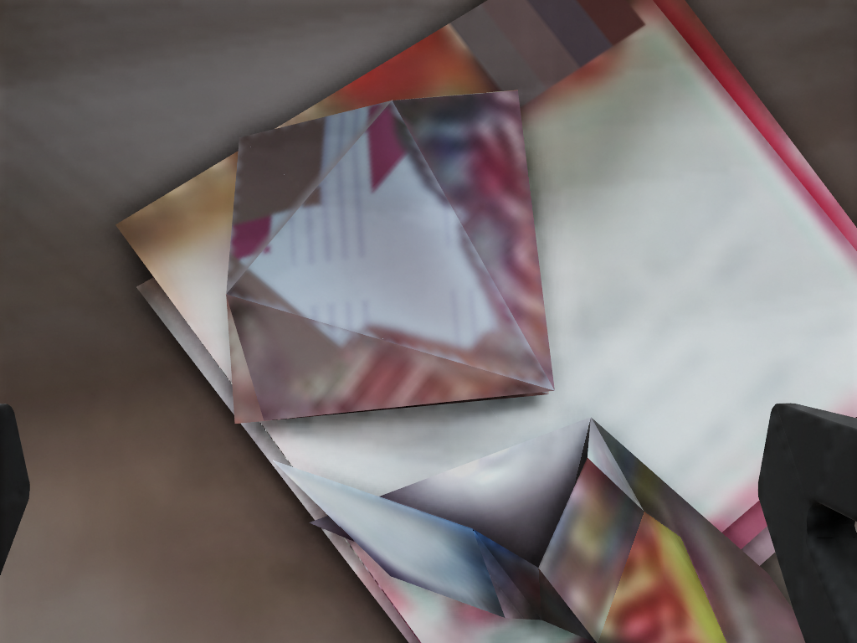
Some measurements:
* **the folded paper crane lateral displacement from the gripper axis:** Right by 4.1 cm
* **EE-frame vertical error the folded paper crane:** Down by 5.4 cm
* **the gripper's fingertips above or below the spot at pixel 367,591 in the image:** Above
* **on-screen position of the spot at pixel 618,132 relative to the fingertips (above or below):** Above
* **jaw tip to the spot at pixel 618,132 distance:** 12.4 cm
